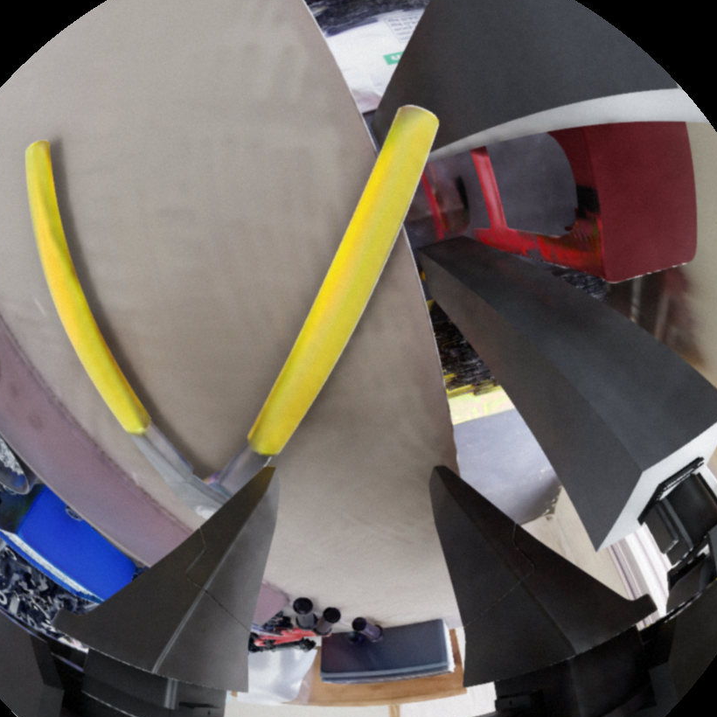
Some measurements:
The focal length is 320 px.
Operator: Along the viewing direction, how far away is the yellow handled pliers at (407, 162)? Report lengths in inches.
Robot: About 2.3 in.
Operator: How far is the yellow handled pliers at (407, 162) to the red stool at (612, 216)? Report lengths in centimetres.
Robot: Approximately 49.8 cm.
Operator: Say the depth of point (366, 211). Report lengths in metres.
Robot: Maybe 0.065 m.
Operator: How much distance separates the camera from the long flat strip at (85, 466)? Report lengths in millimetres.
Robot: 99 mm, roughly.
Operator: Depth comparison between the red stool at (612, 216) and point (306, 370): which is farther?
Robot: It's the red stool at (612, 216).
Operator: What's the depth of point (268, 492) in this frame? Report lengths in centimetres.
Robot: About 8.2 cm from the camera.
